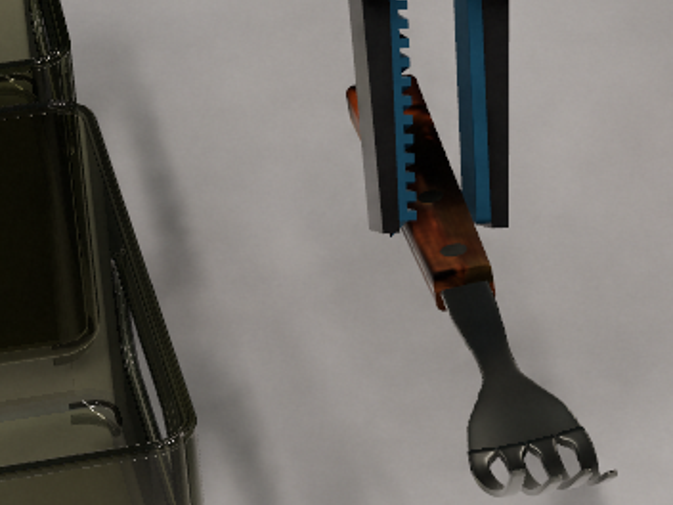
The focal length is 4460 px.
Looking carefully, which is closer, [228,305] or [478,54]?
[478,54]

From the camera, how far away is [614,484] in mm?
964

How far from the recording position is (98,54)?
3.846ft

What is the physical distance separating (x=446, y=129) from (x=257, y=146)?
0.048 meters

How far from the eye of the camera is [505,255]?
1060 millimetres

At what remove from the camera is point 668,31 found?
1.161 metres

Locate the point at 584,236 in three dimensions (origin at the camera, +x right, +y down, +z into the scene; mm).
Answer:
(59, -4, 1066)

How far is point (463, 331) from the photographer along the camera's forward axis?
2.945 ft

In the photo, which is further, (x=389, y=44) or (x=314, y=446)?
(x=314, y=446)

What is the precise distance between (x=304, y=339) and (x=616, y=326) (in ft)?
0.237

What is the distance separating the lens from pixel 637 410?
992 mm

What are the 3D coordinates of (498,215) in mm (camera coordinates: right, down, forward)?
(34, -8, 933)

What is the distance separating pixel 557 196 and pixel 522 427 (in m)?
0.222

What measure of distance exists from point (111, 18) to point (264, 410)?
0.216 metres

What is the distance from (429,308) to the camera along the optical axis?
104.0 cm

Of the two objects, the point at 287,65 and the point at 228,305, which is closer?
the point at 228,305

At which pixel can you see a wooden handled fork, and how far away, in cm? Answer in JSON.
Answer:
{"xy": [543, 423], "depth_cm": 86.8}

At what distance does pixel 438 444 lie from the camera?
3.231 feet
